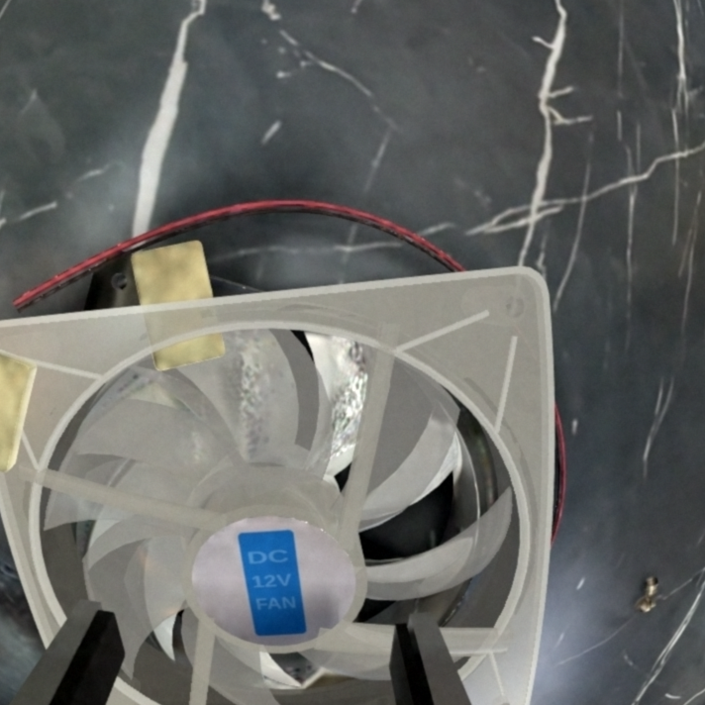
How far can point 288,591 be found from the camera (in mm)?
98

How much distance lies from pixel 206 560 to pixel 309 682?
0.073 metres

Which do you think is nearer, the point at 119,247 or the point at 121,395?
the point at 119,247

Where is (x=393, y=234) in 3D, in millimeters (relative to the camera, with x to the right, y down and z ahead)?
(10, -28, 119)

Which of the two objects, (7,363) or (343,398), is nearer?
(7,363)

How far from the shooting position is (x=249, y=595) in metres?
0.097

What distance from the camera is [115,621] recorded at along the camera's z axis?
7.6cm

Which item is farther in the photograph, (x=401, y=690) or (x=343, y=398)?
(x=343, y=398)

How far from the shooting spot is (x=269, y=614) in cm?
9.8

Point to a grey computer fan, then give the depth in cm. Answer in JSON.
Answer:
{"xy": [224, 490], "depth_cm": 10.8}

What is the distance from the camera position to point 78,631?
6.8cm

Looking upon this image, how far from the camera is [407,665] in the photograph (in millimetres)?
70

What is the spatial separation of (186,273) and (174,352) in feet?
0.050

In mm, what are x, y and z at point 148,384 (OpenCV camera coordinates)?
(-56, 10, 131)

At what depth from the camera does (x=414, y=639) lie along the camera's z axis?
7.7 centimetres

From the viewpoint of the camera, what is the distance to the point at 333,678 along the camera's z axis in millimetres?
134
